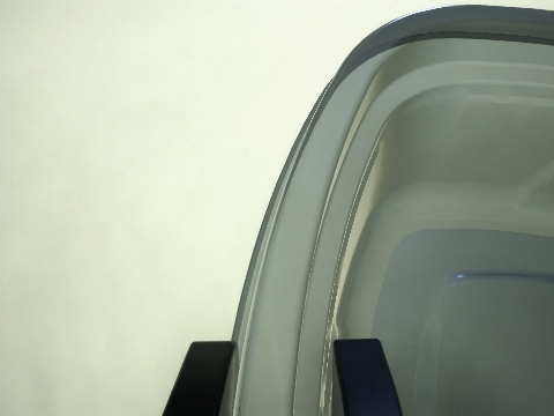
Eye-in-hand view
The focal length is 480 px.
Q: Estimate the distance from the camera to point [79, 390]. I need it in inches. Answer in JSON.
A: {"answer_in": 5}
Q: From the camera's point of view, which is nearer: point [90, 172] or point [172, 322]? Answer in JSON.
A: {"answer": "point [172, 322]"}
Q: Say how far point [142, 49] is from point [227, 245]. I need it in inches. Answer in JSON.
A: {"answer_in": 3}
Q: Is point [142, 49] farther from the camera than point [227, 245], or is it the other way around? Answer in JSON.
A: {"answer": "point [142, 49]"}
Q: Are the camera and point [99, 217] less than 10 in apart? Answer in JSON.
A: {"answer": true}
Q: Give the depth of point [49, 258] relative to the camera. I need it in inches. Answer in JSON.
A: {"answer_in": 6}
